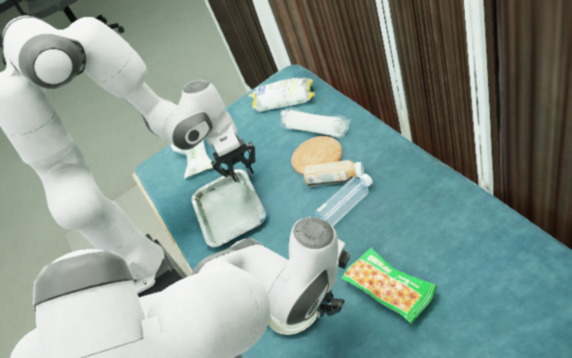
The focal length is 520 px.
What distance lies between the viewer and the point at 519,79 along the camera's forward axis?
102.7 centimetres

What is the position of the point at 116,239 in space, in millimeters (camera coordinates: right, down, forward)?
(-422, 150, 1299)

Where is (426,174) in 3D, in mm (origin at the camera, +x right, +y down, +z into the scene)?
(369, -11, 1365)

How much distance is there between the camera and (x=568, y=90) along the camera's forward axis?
3.208 feet

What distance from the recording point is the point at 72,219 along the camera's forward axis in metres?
1.13

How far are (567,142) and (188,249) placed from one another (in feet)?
3.19

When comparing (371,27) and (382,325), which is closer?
(382,325)

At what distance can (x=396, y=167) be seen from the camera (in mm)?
1415

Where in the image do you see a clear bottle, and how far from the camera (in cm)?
(357, 185), 134.6 cm

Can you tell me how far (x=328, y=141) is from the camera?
61.38 inches

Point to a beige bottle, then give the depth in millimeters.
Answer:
(336, 176), 1417 millimeters

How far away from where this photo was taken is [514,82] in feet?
3.42

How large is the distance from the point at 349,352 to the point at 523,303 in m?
0.37

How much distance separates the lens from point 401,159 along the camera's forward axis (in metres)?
1.43

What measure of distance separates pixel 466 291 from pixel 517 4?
0.58 meters

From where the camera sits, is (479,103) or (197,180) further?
(197,180)

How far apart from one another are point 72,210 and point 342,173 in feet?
2.23

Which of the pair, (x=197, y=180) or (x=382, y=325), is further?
(x=197, y=180)

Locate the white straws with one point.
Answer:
(286, 121)

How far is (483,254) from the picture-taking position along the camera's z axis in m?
1.16

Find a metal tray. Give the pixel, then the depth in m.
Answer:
(224,199), 1.541 m
